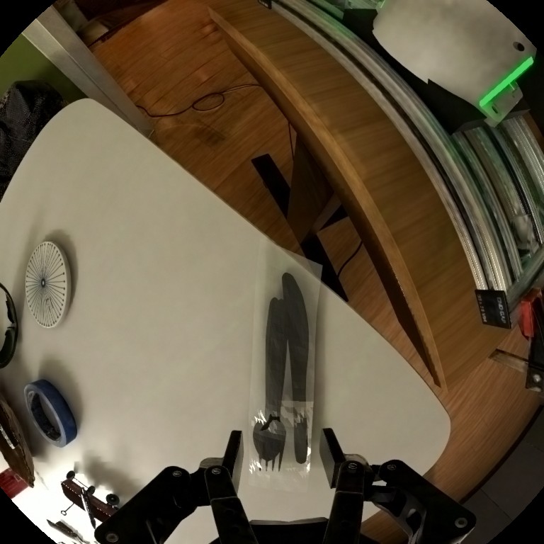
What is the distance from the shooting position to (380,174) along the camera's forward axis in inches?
7.14

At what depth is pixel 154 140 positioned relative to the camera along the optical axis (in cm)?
95.7

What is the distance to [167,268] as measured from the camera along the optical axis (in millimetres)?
194

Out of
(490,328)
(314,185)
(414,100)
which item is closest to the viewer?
(414,100)

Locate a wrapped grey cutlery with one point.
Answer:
(284, 402)

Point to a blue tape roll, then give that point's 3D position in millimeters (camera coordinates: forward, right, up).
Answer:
(52, 399), at (172, -268, -155)

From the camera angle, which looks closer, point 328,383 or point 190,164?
point 328,383

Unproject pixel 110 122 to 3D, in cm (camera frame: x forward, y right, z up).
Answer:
(20.5, -19.9, 18.3)

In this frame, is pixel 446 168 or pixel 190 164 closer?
pixel 446 168

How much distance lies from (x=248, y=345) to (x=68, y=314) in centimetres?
20.8

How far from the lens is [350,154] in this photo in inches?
7.19

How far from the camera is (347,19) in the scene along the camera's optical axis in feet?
0.451

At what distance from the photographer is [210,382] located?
0.188 m

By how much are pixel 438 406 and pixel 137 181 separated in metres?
0.384

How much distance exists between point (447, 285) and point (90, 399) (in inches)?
15.47

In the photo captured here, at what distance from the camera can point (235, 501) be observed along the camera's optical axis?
0.060m

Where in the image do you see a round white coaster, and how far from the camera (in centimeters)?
(54, 273), 18.9 centimeters

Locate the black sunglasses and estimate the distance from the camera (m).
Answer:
(11, 310), 0.196 m

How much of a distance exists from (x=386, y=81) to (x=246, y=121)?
98.0cm

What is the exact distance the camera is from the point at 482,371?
87.1 centimetres

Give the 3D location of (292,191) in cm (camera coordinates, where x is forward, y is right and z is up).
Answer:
(50.7, 4.5, 17.8)
